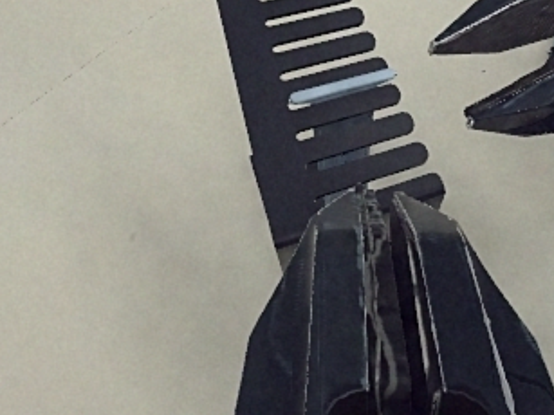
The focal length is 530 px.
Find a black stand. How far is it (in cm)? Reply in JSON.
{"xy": [273, 165], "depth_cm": 14.3}
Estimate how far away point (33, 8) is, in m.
0.383
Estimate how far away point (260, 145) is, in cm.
14.5
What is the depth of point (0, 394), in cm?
27.2
